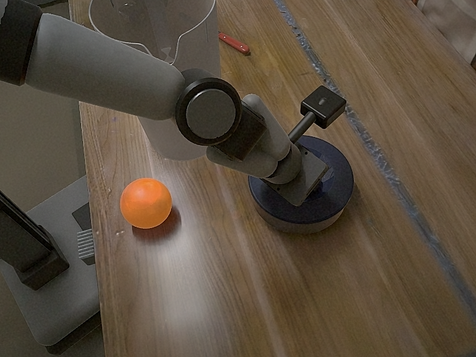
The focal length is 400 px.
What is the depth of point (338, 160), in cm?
61.2
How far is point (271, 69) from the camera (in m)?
0.800
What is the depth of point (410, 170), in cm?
65.4
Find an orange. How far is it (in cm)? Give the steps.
Pixel: (148, 209)
Edges: (120, 203), (171, 203)
Apparent size = 171 - 120 = 51 px
Actual size ≈ 7.4 cm
Depth = focal length * actual size / apparent size = 400 * 7.4 / 51 = 58.0 cm
